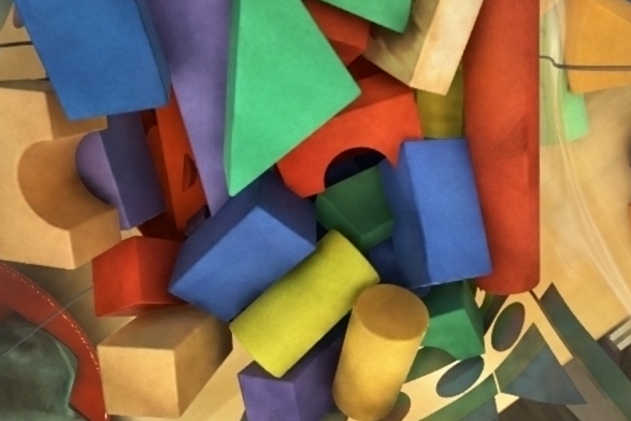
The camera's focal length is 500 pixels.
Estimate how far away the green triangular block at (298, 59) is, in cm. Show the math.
Physical size: about 4.8 cm
Endpoints: (228, 56), (341, 61)
Size in the image = sqrt((341 - 228)^2 + (61 - 56)^2) = 113 px
Depth = focal length * physical size / size in the image = 500 * 4.8 / 113 = 21.2 cm
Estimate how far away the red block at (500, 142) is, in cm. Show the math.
Physical size: about 3.6 cm
Endpoints: (467, 142), (539, 142)
Size in the image = 539 - 467 = 72 px
Depth = focal length * physical size / size in the image = 500 * 3.6 / 72 = 25.0 cm
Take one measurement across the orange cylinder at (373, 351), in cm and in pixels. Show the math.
Physical size: about 3.7 cm
Endpoints: (345, 339), (410, 367)
Size in the image = sqrt((410 - 345)^2 + (367 - 339)^2) = 71 px
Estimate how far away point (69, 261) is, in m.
0.22
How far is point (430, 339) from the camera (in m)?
0.30
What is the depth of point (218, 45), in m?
0.22
